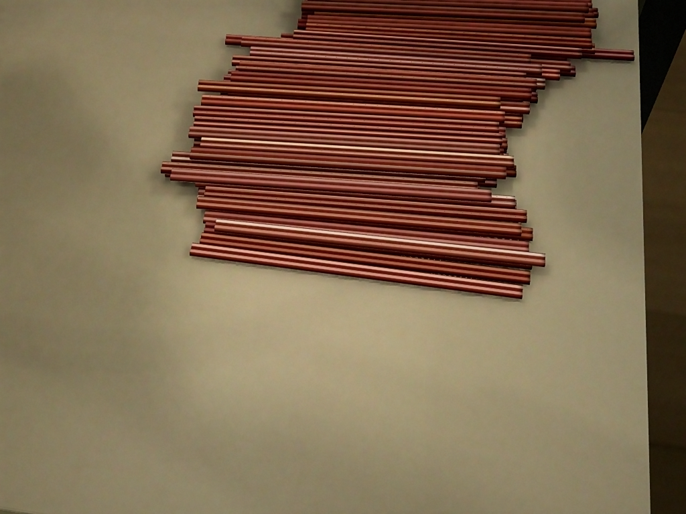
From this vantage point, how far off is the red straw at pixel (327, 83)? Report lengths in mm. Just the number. 412
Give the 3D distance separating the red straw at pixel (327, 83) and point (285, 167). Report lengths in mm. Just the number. 46
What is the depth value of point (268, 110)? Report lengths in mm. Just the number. 406
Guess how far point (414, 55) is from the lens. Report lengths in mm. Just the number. 426
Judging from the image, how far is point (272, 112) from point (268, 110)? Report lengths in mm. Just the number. 2
